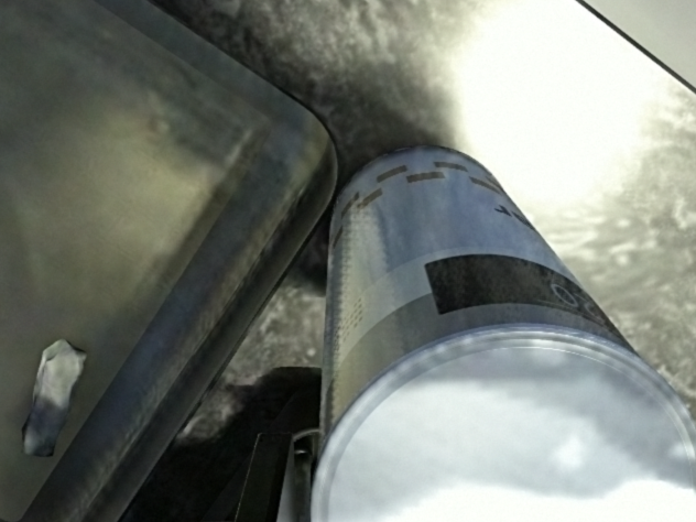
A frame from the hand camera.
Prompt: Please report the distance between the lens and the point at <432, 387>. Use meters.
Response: 0.139

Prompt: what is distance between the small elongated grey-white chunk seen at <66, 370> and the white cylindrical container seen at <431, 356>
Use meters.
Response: 0.400

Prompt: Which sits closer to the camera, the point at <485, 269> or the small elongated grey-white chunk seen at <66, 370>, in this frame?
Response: point at <485, 269>

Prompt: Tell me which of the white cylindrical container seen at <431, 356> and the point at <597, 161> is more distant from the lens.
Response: point at <597, 161>

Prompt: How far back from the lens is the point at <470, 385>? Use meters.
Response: 0.139

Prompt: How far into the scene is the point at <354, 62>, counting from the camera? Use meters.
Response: 0.295

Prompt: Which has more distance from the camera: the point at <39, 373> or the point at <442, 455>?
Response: point at <39, 373>

